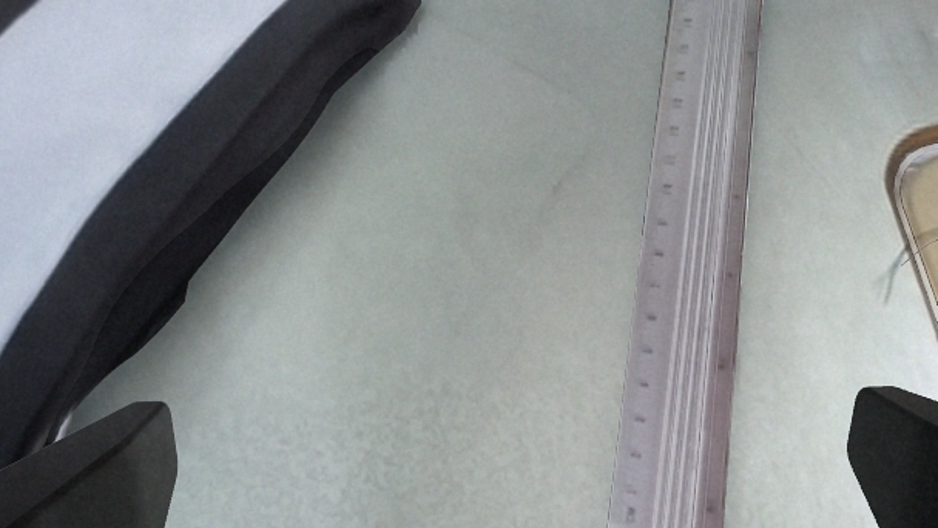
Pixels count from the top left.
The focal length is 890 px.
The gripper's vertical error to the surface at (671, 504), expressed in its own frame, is 3.2 inches down.
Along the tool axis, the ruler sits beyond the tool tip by 5.1 inches.
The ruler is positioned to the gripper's right.
